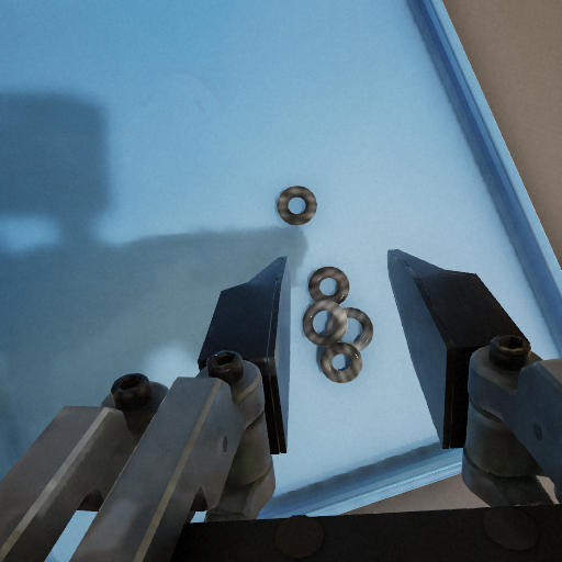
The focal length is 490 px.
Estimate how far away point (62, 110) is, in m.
0.192
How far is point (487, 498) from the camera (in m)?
0.074
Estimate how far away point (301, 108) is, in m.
0.186
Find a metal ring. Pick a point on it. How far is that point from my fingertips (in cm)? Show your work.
Where the fingertips would meet: at (337, 262), depth ≈ 13.6 cm
Metal ring: at (284, 216), depth ≈ 17.8 cm
Forward = object depth − fingertip depth = 17.8 − 13.6 = 4.2 cm
Right of the fingertips ≈ -1.4 cm
Down from the fingertips ≈ -1.8 cm
Total distance = √(forward² + right² + down²) = √(4.2² + (-1.4)² + (-1.8)²) = 4.8 cm
